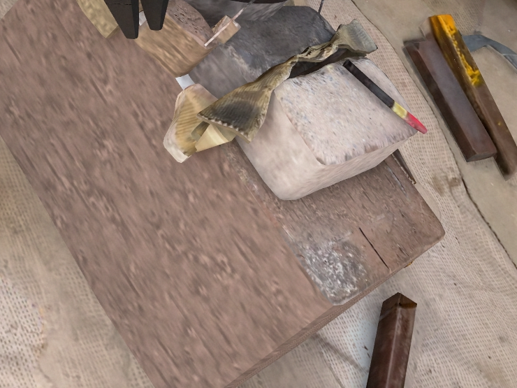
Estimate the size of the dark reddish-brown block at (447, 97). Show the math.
Real size: about 20.3 cm
Edge pixels: (415, 42), (484, 159)
Size in pixels = sqrt((484 - 415)^2 + (159 - 42)^2) = 136 px
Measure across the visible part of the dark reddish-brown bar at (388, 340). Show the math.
Real size: about 4.4 cm
Edge pixels: (375, 338), (410, 345)
Size in pixels = sqrt((410 - 375)^2 + (345 - 338)^2) = 36 px
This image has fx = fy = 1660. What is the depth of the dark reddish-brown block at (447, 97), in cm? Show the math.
Depth = focal length * real size / size in pixels = 1660 * 20.3 / 136 = 247.8 cm
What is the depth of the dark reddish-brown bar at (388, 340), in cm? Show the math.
Depth = focal length * real size / size in pixels = 1660 * 4.4 / 36 = 202.9 cm
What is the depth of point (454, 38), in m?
2.515
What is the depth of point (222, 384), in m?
1.721
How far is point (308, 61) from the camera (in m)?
1.713
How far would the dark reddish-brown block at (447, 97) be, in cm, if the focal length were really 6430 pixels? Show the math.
Depth = focal length * real size / size in pixels = 6430 * 20.3 / 136 = 959.8 cm
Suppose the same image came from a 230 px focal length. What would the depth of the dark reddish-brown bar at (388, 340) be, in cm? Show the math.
Depth = focal length * real size / size in pixels = 230 * 4.4 / 36 = 28.1 cm
